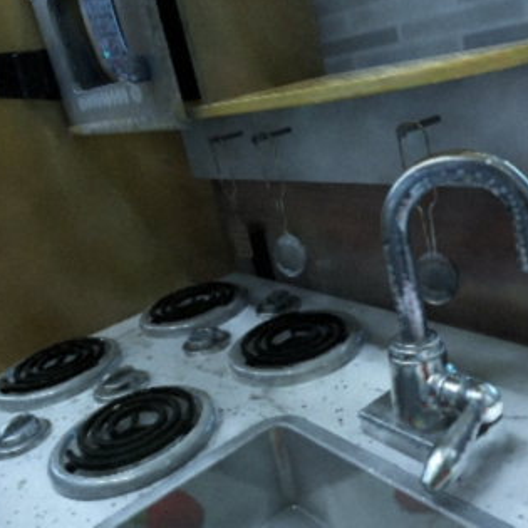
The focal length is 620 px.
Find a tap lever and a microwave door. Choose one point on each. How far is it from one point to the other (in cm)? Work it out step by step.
Tap lever: pixel (445, 453), depth: about 35.2 cm
Microwave door: pixel (101, 29), depth: about 44.7 cm
Offset across the image: about 35.8 cm
Depth offset = 44.7 - 35.2 = 9.5 cm
Straight-line distance = sqrt(offset across the image^2 + depth offset^2) = sqrt(35.8^2 + 9.5^2) = 37.0 cm
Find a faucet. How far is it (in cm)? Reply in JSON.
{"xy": [480, 171], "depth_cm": 34.8}
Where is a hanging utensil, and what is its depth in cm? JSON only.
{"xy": [431, 264], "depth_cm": 48.7}
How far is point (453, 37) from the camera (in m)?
0.44
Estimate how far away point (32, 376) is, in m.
0.63
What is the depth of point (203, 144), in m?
0.77
